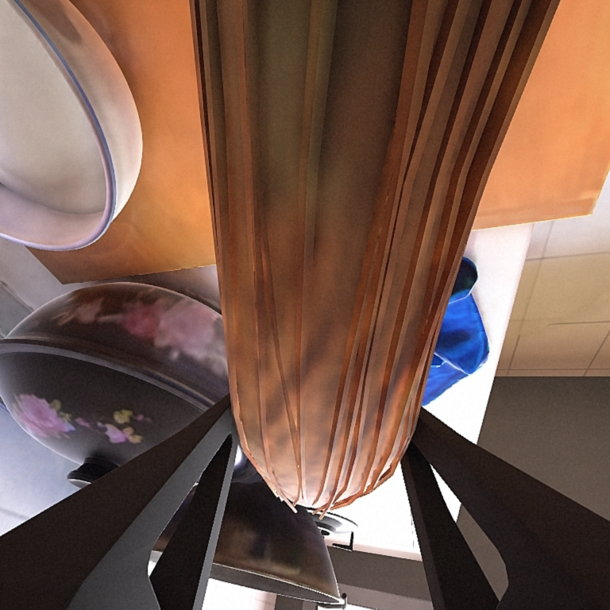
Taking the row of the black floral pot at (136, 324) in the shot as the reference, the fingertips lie below it.
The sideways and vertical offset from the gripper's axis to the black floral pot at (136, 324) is 14.3 cm to the left and 3.3 cm down.
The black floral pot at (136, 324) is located 19.2 cm from the end effector's fingertips.
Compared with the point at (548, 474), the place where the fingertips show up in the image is higher.
